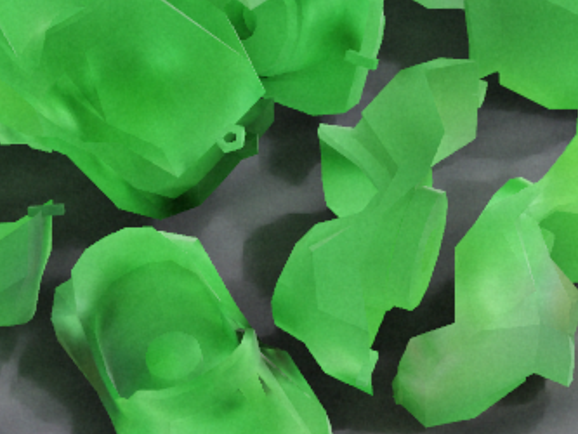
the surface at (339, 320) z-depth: 230 mm
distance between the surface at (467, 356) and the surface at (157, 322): 59 mm
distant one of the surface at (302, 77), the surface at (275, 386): the surface at (302, 77)
